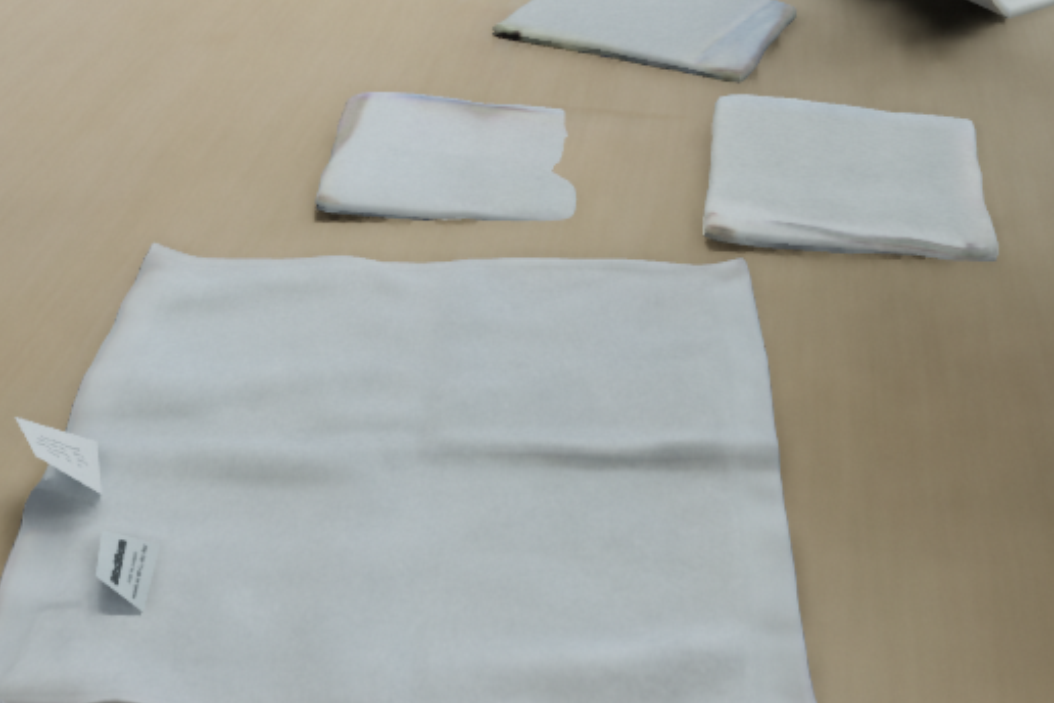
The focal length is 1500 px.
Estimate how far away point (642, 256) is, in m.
0.771
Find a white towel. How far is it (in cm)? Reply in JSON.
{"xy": [387, 526], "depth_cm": 60.5}
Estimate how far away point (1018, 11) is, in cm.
99.7
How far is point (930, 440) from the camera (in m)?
0.639
